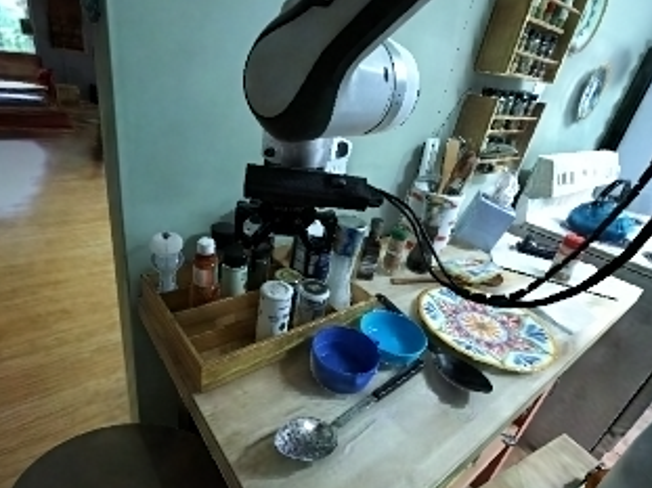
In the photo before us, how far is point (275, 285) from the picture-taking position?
573 mm

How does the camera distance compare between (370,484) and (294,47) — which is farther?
(370,484)

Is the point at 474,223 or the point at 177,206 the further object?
the point at 474,223

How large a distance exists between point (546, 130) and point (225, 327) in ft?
5.050

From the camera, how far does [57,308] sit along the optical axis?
72.56 inches

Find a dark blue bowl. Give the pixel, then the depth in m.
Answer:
[351, 367], 0.609 m

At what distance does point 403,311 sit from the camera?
79.0cm

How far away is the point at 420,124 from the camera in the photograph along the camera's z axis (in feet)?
3.314

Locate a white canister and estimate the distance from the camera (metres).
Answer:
(273, 313), 0.554 metres

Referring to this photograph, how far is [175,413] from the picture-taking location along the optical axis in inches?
34.59

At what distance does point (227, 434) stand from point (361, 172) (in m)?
0.677

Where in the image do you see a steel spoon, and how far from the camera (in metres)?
[311,449], 0.458 metres

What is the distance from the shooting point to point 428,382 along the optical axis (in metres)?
0.618

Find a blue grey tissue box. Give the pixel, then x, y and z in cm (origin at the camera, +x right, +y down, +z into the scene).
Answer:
(485, 225), at (45.4, -5.4, 111.2)

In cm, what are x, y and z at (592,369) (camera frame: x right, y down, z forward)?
(94.4, 45.3, 141.0)

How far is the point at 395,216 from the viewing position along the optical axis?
44.20 inches

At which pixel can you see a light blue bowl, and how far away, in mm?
(388,325), 708 mm

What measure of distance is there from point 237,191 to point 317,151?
33.0cm

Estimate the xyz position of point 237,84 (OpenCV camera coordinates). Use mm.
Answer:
(-157, -278, 627)

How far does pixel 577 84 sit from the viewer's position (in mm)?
1545

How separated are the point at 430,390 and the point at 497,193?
77.4 cm

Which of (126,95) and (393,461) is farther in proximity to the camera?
(126,95)
